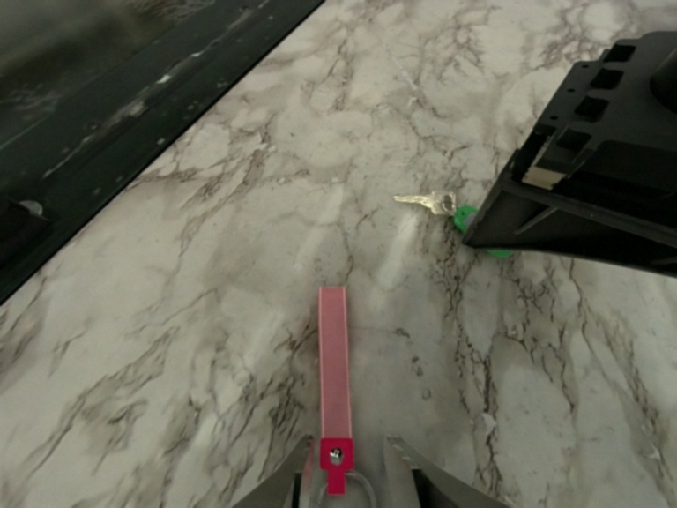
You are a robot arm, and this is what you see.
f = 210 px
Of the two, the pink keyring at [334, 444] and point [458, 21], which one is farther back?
point [458, 21]

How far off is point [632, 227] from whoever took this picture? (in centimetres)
7.0

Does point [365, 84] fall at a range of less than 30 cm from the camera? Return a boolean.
True

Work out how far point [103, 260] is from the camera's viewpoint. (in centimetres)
15.1

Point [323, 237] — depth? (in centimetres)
16.0

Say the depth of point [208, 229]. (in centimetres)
16.1

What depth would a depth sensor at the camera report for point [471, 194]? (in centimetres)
17.6

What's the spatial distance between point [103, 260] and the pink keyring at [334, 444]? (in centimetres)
19.9

